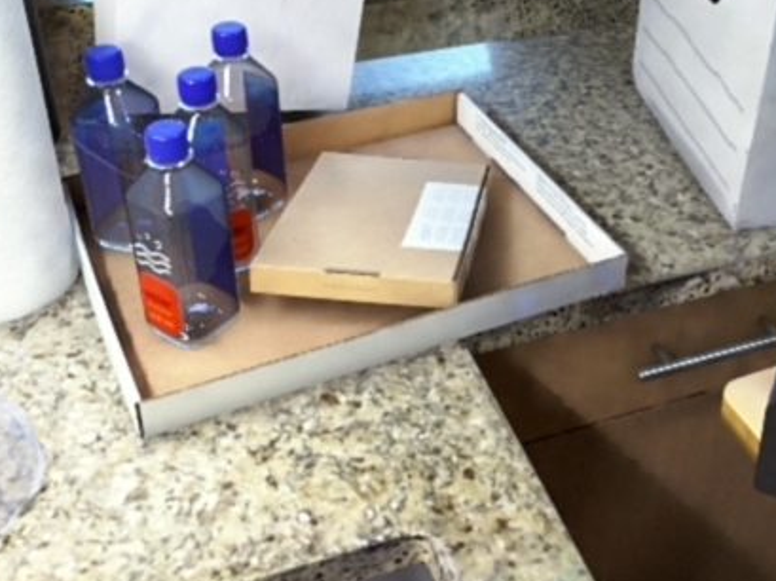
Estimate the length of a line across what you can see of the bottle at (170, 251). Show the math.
Physical span ≈ 7.1 cm
Edge pixels: (135, 257), (231, 241)
Span in pixels = √((231 − 135)² + (257 − 241)²) = 97 px
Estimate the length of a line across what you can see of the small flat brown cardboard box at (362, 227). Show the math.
Physical span ≈ 16.8 cm
Edge pixels: (277, 221), (477, 237)
Span in pixels = √((477 − 277)² + (237 − 221)²) = 201 px
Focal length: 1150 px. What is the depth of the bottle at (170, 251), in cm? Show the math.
Depth = focal length × physical span ÷ span in pixels = 1150 × 7.1 ÷ 97 = 84.2 cm
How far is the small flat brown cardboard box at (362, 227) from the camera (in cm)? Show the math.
Depth = focal length × physical span ÷ span in pixels = 1150 × 16.8 ÷ 201 = 96.1 cm
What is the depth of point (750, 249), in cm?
103.3
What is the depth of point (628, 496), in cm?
120.3
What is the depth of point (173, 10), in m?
1.043
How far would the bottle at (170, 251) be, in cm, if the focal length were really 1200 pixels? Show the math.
Depth = focal length × physical span ÷ span in pixels = 1200 × 7.1 ÷ 97 = 87.8 cm
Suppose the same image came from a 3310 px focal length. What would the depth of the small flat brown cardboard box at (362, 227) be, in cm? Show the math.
Depth = focal length × physical span ÷ span in pixels = 3310 × 16.8 ÷ 201 = 276.7 cm
